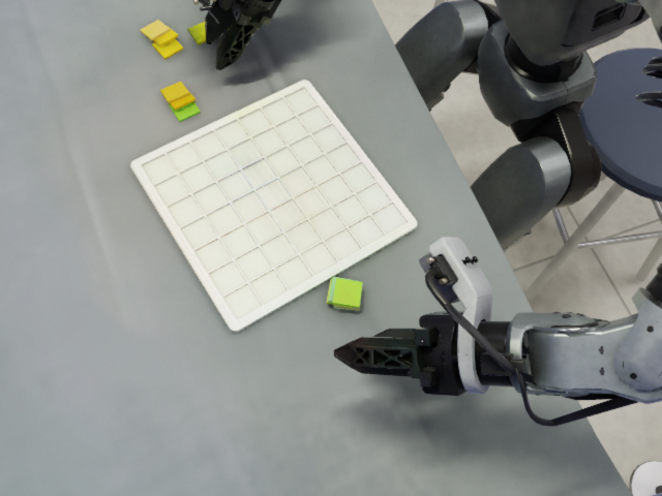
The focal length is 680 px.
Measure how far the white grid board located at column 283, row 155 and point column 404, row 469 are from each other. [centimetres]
35.4
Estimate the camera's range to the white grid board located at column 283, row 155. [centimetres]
75.5
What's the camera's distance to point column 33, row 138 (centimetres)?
74.7
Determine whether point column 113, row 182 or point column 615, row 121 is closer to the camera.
point column 113, row 182
